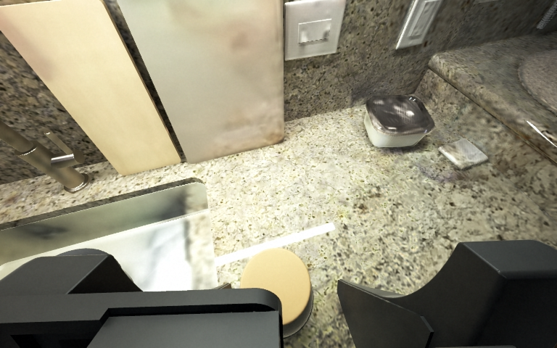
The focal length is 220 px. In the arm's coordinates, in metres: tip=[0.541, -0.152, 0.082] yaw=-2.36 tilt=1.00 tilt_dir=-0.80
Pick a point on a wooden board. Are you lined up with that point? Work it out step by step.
Wooden board: at (108, 112)
Where the gripper would land if lowered vertically: (284, 287)
Gap right in the image ≈ -0.307 m
Gap up in the image ≈ 0.306 m
Image right, in the arm's axes = (cos(yaw), sin(yaw)) = (cos(-2.36), sin(-2.36)) = (-0.710, -0.704)
Image up, in the arm's axes = (-sin(yaw), cos(yaw)) = (0.704, -0.710)
Move = gap right * image right + gap up * image up = -0.307 * (-0.710, -0.704) + 0.306 * (0.704, -0.710) = (0.433, -0.001) m
Goal = tip + move = (0.541, -0.152) + (0.433, -0.001) = (0.974, -0.153) m
Distance to move = sqrt(0.433^2 + (-0.001)^2) = 0.433 m
Lined up (within 0.02 m)? 0.433 >= 0.02, so no
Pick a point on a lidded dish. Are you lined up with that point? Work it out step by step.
Lidded dish: at (394, 128)
Where the gripper would land if lowered vertically: (284, 287)
Gap right in the image ≈ 0.258 m
Gap up in the image ≈ 0.321 m
Image right, in the arm's axes = (cos(yaw), sin(yaw)) = (cos(-2.36), sin(-2.36)) = (-0.710, -0.704)
Image up, in the arm's axes = (-sin(yaw), cos(yaw)) = (0.704, -0.710)
Move = gap right * image right + gap up * image up = 0.258 * (-0.710, -0.704) + 0.321 * (0.704, -0.710) = (0.043, -0.410) m
Goal = tip + move = (0.541, -0.152) + (0.043, -0.410) = (0.584, -0.562) m
Distance to move = sqrt(0.043^2 + (-0.410)^2) = 0.412 m
Lined up (within 0.02 m)? 0.412 >= 0.02, so no
